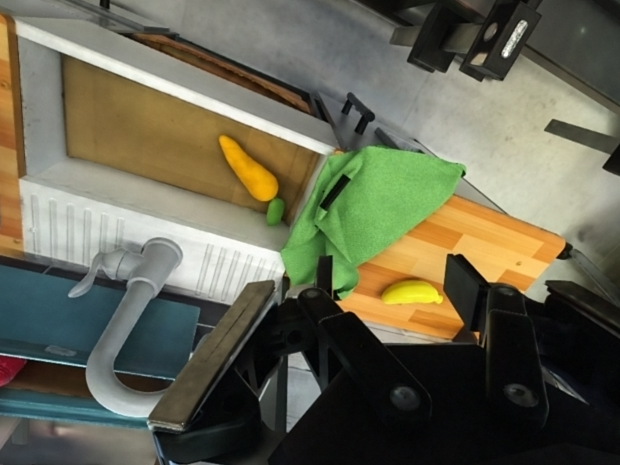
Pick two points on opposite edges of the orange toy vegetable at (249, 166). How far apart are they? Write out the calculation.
Actual size ~ 13.3 cm
Opposite edges: (232, 139), (281, 216)
Apparent size = sqrt((281 - 232)**2 + (216 - 139)**2) = 91 px
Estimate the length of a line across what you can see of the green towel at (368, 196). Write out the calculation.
Actual size ~ 23.8 cm
Opposite edges: (288, 275), (414, 152)
Apparent size = sqrt((414 - 288)**2 + (275 - 152)**2) = 176 px
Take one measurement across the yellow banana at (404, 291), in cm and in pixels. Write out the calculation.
Actual size ~ 7.8 cm
Opposite edges: (384, 291), (436, 291)
Apparent size = 436 - 384 = 52 px
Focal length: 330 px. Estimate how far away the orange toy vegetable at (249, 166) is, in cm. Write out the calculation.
Depth = focal length * actual size / apparent size = 330 * 13.3 / 91 = 48.2 cm
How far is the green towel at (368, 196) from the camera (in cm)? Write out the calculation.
Depth = focal length * actual size / apparent size = 330 * 23.8 / 176 = 44.6 cm
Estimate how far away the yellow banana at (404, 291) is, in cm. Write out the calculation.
Depth = focal length * actual size / apparent size = 330 * 7.8 / 52 = 49.5 cm
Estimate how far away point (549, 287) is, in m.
0.118
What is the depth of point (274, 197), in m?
0.490
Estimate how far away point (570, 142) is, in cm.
102.9
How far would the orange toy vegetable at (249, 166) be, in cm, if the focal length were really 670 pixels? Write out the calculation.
Depth = focal length * actual size / apparent size = 670 * 13.3 / 91 = 97.9 cm
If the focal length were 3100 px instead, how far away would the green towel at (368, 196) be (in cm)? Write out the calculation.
Depth = focal length * actual size / apparent size = 3100 * 23.8 / 176 = 419.2 cm
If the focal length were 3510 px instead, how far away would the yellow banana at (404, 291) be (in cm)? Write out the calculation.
Depth = focal length * actual size / apparent size = 3510 * 7.8 / 52 = 526.5 cm
